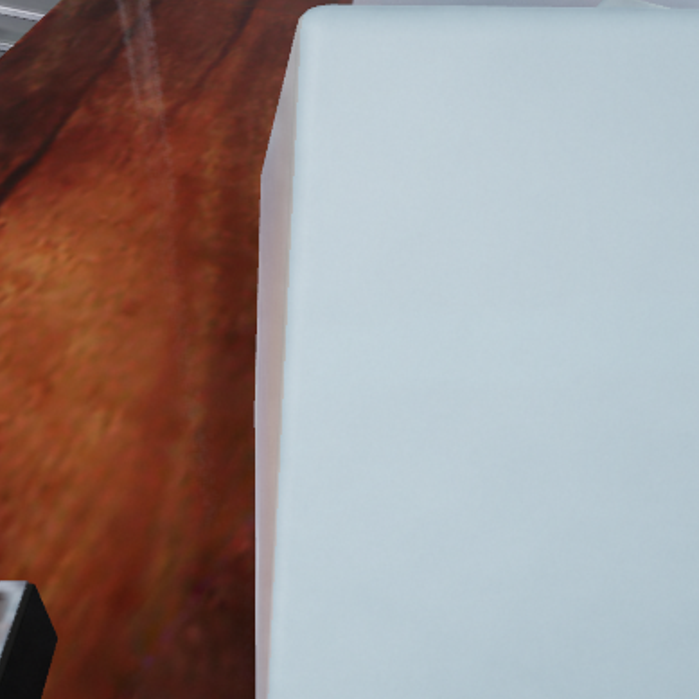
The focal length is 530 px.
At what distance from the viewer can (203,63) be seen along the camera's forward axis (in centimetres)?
32.2

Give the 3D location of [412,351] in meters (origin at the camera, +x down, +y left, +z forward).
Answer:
(0.001, -0.003, 0.033)

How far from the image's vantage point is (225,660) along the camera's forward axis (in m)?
0.129

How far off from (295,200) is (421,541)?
23mm

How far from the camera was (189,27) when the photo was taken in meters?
0.347

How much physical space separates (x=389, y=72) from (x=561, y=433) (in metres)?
0.023

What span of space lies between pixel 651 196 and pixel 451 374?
0.043 feet

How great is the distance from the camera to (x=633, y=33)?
3.1cm

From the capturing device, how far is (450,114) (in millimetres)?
30

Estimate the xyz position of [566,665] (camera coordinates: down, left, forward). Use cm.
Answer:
(2.4, -1.6, 4.1)

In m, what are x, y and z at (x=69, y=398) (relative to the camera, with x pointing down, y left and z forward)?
(0.018, 0.100, 0.170)

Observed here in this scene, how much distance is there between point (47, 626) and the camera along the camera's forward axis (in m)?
0.085

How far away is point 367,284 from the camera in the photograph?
3.1 centimetres

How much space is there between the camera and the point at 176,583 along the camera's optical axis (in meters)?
0.139

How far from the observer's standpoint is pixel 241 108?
29.8cm
